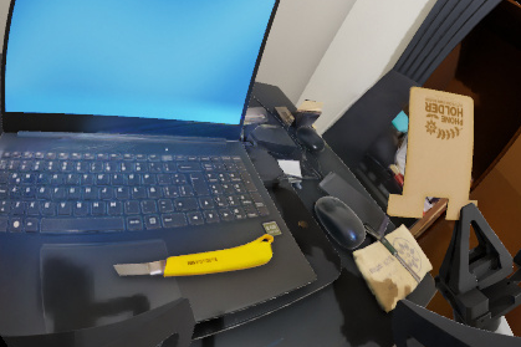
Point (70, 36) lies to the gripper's left.
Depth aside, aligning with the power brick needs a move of 2 inches left and 2 inches up.
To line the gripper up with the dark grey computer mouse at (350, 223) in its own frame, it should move 3 inches right and 3 inches down.
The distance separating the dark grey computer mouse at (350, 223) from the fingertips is 11 inches.
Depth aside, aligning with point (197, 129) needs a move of 5 inches left and 3 inches up.
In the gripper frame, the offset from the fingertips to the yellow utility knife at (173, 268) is 4 inches left, 2 inches down and 3 inches forward.
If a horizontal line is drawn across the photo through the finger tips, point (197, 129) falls above it.
